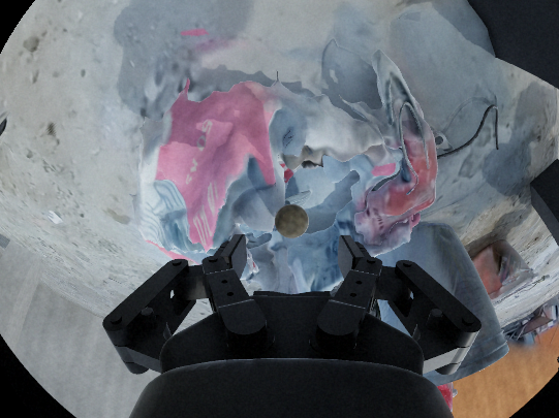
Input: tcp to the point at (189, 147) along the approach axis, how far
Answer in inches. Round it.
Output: 4 in.
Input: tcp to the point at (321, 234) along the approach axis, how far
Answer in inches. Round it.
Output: 12 in.
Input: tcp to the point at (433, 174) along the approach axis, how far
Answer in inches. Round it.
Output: 7 in.
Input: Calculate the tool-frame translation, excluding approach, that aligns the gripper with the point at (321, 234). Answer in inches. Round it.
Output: Right: 2 in / down: 4 in.
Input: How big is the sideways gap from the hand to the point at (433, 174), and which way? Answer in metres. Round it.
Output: Right: 0.23 m.
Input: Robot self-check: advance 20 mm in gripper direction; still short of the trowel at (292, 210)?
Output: Yes.
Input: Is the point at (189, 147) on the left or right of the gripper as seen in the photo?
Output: Left.
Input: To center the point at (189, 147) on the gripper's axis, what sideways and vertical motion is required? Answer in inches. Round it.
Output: Left: 5 in / up: 3 in.
